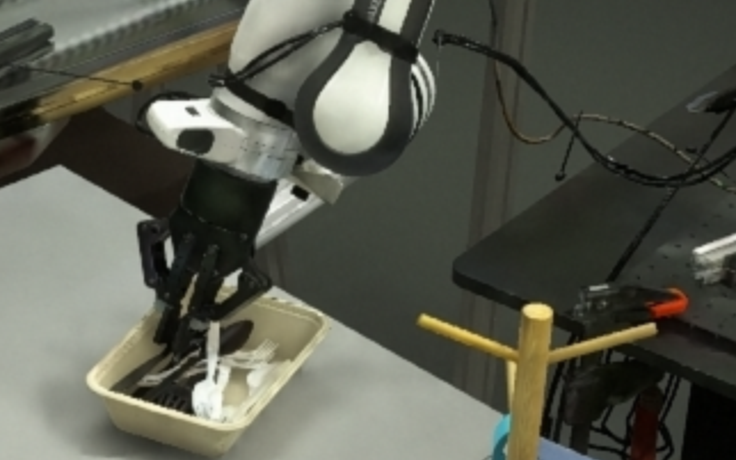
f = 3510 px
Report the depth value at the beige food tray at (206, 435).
2.98 m
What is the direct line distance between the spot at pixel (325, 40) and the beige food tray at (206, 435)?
0.35 m
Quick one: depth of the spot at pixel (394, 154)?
2.91 m
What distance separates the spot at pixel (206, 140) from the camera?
2.99 m
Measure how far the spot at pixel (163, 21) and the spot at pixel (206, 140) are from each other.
0.78 m
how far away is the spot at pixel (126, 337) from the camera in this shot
3.07 m
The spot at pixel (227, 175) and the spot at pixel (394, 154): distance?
0.18 m
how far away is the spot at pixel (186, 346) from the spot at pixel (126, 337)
0.06 m
